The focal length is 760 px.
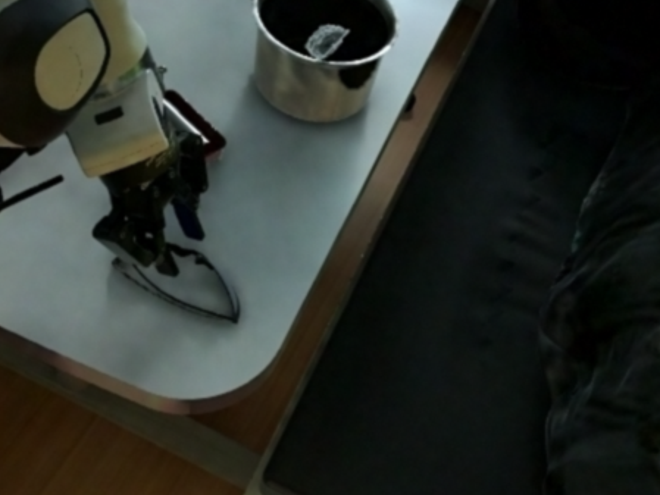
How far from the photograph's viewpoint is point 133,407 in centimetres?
139.1

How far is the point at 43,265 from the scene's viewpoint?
742 mm

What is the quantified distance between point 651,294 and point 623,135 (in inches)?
15.08

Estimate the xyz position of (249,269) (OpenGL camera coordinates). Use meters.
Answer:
(-0.083, -0.023, -0.780)

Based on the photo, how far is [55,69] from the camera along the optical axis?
461 mm

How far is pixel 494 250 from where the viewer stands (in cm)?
112.1

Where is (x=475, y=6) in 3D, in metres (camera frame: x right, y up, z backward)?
(0.438, 0.725, -2.283)

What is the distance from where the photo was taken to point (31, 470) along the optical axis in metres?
1.339

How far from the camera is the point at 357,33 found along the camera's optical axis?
0.956 meters

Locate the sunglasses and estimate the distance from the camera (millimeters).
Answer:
(203, 259), 730 millimeters

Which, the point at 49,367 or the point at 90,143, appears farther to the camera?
the point at 49,367

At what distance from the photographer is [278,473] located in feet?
2.893

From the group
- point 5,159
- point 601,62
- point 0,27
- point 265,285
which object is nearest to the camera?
point 0,27

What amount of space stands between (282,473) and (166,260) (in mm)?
323

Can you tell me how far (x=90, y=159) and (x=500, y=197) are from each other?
2.560 ft

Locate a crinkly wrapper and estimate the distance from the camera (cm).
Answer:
(324, 41), 81.1 cm

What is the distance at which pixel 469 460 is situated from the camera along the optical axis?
0.931 metres

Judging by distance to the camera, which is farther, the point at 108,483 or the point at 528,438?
the point at 108,483

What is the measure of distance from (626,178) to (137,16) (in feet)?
2.364
